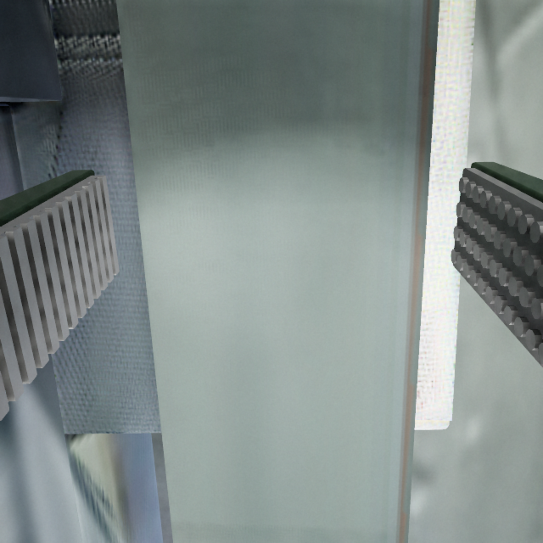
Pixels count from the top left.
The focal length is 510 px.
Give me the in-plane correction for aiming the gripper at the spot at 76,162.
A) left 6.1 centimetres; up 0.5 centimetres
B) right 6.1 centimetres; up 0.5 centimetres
A
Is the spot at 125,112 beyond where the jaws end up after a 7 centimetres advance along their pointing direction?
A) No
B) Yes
A
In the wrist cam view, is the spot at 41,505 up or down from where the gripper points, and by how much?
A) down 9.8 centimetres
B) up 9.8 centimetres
A
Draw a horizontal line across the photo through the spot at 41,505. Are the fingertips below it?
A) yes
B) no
B
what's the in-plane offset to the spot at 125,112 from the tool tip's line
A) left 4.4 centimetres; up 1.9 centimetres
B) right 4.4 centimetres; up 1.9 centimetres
A
